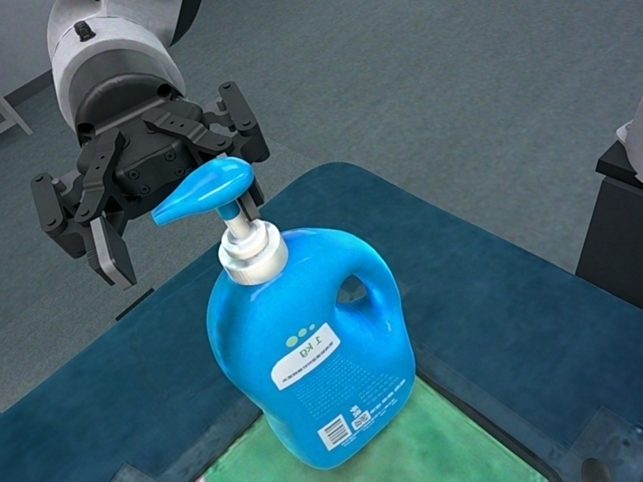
Q1. What distance separates point (591, 317) from the blue pump bottle at (308, 399), in millimetres?
A1. 349

Q2. Report the depth value at the blue pump bottle at (308, 399). [millimetres]
A2. 308

Q3. From where this photo was taken, how far away is point (333, 205), in millimetres?
A3. 692

Q4. Is point (295, 474) less than 1000 mm out from the lens? Yes or no?
A4. Yes.

Q5. What's the z-distance of point (257, 141) from the camera, in millimetres?
A5. 265

Q6. What's the camera's distance to point (633, 390), in millimetres?
A6. 440

